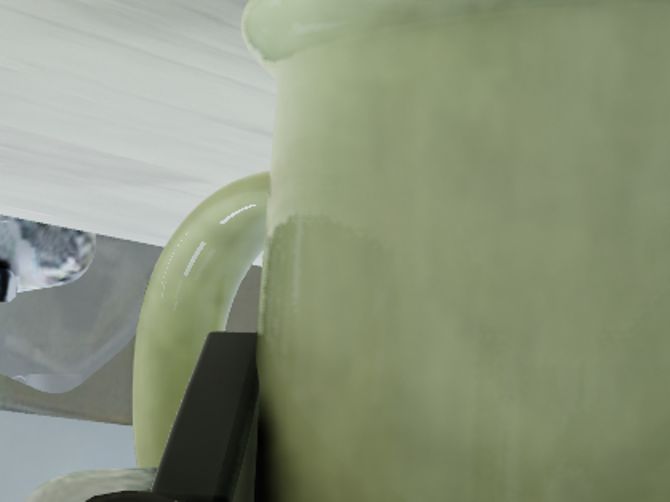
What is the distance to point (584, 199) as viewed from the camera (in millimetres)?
113

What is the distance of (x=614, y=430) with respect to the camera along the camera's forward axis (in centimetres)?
11.0

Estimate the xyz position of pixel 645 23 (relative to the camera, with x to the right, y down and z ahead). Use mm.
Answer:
(25, -19, 113)

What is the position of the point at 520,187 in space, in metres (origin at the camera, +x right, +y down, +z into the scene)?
(0.015, -0.005, 0.116)

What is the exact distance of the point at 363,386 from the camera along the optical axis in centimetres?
12.3

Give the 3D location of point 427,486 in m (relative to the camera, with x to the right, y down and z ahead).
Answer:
(0.008, 0.019, 0.117)

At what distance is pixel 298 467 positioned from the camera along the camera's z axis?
13.0 centimetres

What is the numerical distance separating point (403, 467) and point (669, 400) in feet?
0.076

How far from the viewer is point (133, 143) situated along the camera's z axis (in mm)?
322

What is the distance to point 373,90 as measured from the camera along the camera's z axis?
0.417 feet

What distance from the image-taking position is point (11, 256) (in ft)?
5.375

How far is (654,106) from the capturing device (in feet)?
0.368

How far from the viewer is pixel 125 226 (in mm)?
474
